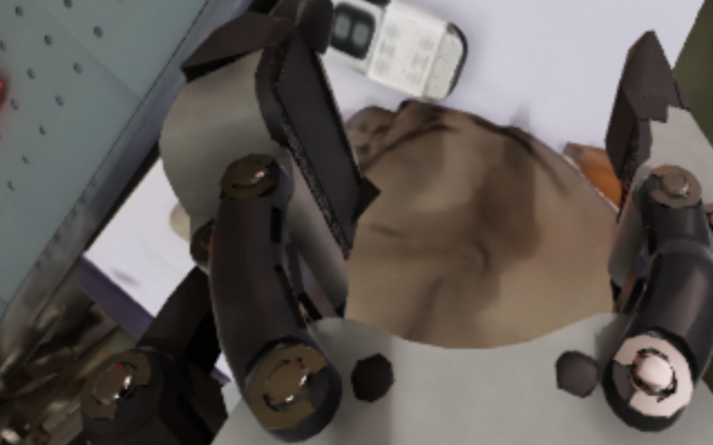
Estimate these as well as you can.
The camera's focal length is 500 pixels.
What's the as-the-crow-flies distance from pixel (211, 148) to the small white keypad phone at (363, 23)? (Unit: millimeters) 195 millimeters
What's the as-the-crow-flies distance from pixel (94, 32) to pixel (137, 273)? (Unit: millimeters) 177 millimeters
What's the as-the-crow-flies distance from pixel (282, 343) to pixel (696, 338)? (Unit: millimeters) 50 millimeters
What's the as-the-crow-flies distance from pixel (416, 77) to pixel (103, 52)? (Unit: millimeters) 207 millimeters
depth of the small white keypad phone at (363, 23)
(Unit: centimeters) 25.9 centimeters
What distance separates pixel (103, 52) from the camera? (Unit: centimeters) 35.1 centimeters
